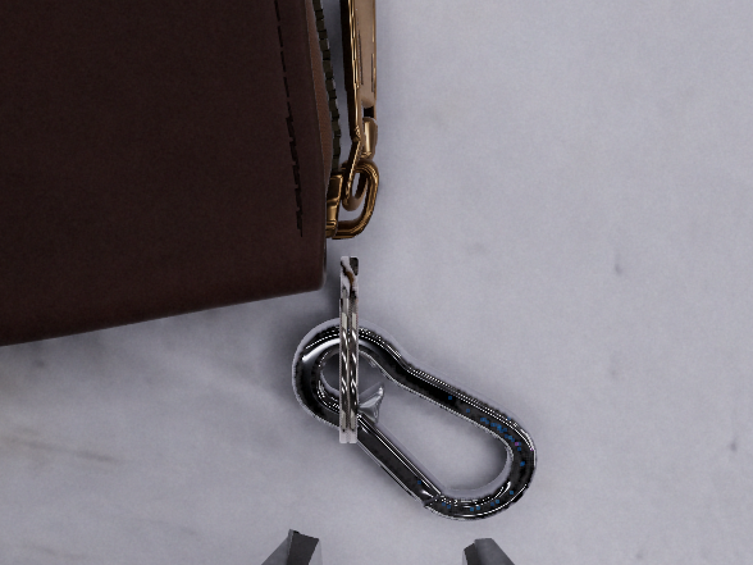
**tcp to the silver split key ring along the approach axis, how far**
about 0.5 inches

**Must the end effector translate rightward to align with the spot at 319,203? Yes or no?**
no

**Gripper aimed at the silver split key ring, within 2 inches? Yes or no?**
yes

**How far from the tips of my gripper is the spot at 498,434?**
about 1.4 inches

**If the hand keeps moving straight where it points, how far until the fingertips are level with the spot at 319,203?**
about 1.0 inches

